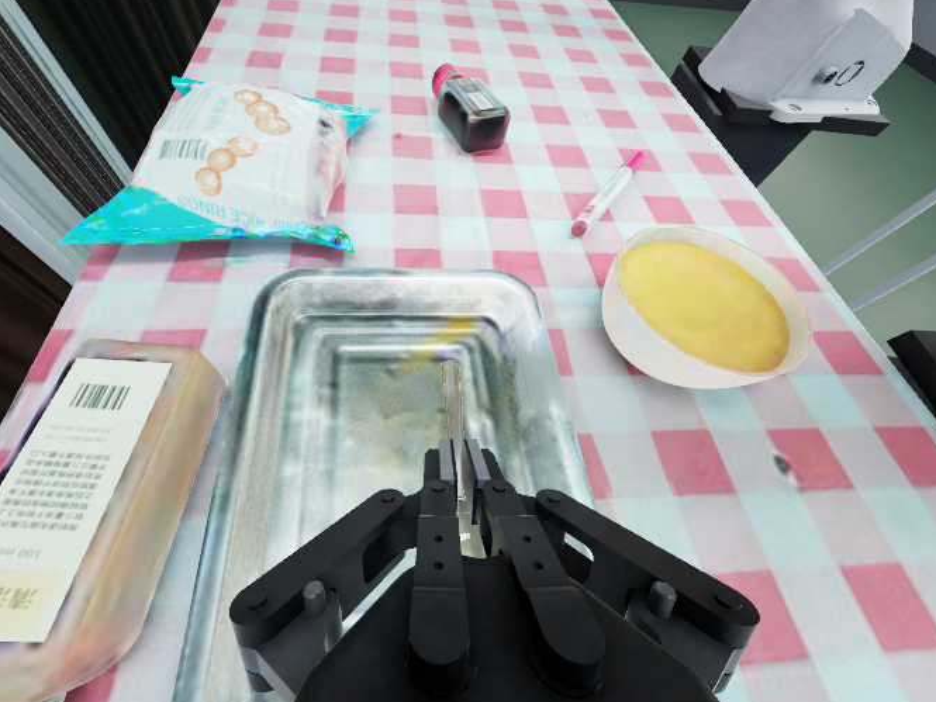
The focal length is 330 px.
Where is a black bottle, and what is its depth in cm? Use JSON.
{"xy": [460, 114], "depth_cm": 31.1}
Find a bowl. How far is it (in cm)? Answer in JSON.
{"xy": [665, 317], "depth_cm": 20.2}
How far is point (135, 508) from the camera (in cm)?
13.9
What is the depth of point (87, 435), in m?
0.146
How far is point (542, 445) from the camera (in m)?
0.190
